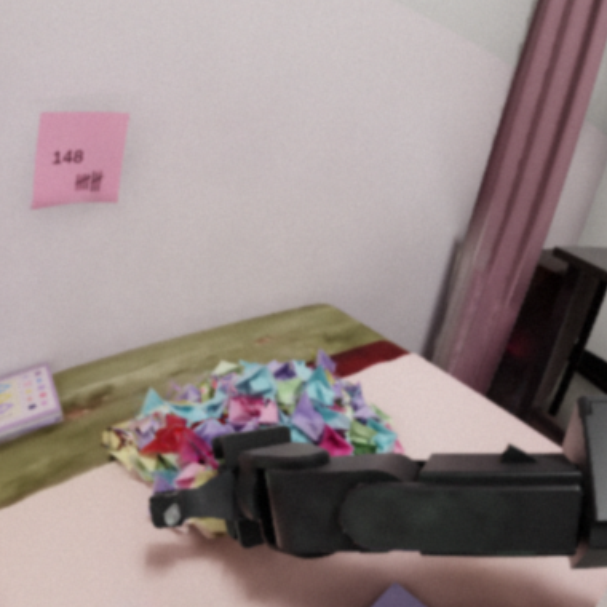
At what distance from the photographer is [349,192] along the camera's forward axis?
96.9 centimetres

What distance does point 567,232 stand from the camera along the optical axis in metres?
1.831

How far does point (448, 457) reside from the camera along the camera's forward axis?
0.917 feet

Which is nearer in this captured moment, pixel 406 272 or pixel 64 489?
pixel 64 489

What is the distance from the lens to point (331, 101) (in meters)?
0.835

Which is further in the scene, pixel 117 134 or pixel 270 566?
pixel 117 134

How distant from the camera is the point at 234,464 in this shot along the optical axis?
0.363 m

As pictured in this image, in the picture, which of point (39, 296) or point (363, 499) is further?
point (39, 296)

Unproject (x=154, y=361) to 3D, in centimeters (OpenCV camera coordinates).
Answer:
(-26.5, 9.1, 76.1)

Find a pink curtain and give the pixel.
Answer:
(526, 178)

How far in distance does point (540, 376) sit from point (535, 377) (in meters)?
0.016

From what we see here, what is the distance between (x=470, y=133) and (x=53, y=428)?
1160mm

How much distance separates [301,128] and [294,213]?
0.568 ft

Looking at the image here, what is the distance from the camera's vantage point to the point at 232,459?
0.363m

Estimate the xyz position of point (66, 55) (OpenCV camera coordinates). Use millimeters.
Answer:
(-351, -366, 526)

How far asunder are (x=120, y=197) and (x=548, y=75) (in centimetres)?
104.4

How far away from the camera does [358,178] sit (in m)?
0.966

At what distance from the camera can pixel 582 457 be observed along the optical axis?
8.78 inches
